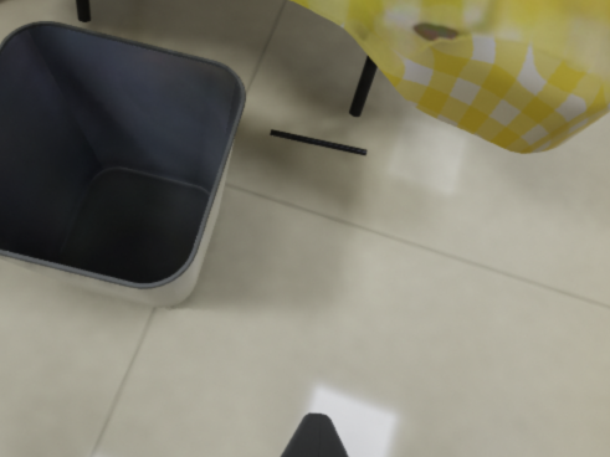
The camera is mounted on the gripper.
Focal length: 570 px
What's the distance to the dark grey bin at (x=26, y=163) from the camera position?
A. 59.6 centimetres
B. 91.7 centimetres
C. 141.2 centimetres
A
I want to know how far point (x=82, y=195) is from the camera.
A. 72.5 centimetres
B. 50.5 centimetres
A
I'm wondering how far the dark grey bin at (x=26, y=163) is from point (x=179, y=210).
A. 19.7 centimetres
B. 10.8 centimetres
A
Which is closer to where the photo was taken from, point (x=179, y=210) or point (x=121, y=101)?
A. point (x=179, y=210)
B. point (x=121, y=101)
B
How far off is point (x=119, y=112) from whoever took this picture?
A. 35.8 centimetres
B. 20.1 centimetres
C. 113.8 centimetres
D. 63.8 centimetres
D
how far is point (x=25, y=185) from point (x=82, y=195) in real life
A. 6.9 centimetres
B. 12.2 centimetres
B
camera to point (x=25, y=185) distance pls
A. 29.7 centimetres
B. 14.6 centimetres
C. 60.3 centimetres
C
